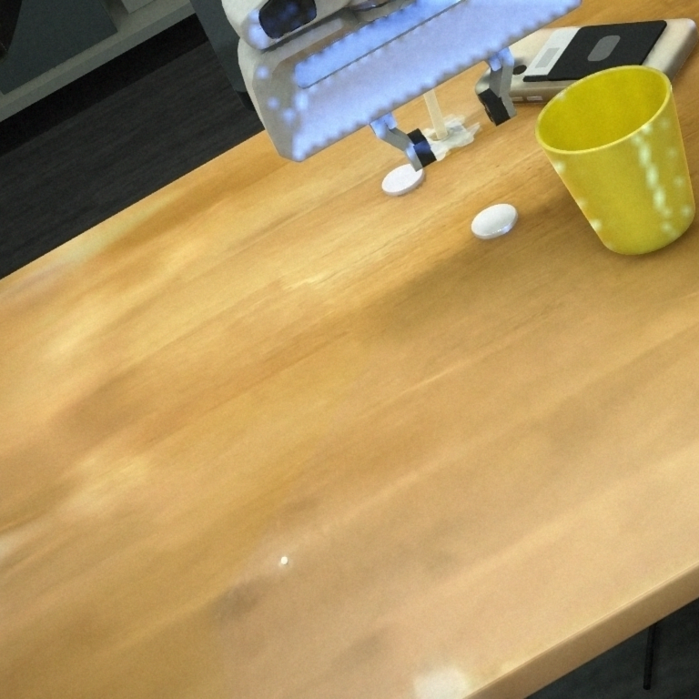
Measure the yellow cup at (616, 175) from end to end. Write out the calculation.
True size ≈ 10.4 cm
Endpoints: (595, 72), (633, 254)
Size in the image = √((633 − 595)² + (254 − 72)²) = 186 px
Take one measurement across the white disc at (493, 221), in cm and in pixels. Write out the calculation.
True size ≈ 2.9 cm
Endpoints: (473, 232), (516, 210)
Size in the image = √((516 − 473)² + (232 − 210)²) = 48 px
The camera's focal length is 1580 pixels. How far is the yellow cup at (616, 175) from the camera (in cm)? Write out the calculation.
Distance from the camera = focal length × true size / size in the image = 1580 × 10.4 / 186 = 88.3 cm
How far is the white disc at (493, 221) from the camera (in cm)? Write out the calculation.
Distance from the camera = focal length × true size / size in the image = 1580 × 2.9 / 48 = 95.5 cm
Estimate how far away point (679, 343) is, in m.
0.814
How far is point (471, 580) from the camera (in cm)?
74.9
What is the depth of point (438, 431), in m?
0.840
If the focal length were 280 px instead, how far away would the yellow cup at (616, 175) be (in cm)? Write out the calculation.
Distance from the camera = focal length × true size / size in the image = 280 × 10.4 / 186 = 15.7 cm
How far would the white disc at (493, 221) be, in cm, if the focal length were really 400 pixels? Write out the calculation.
Distance from the camera = focal length × true size / size in the image = 400 × 2.9 / 48 = 24.2 cm
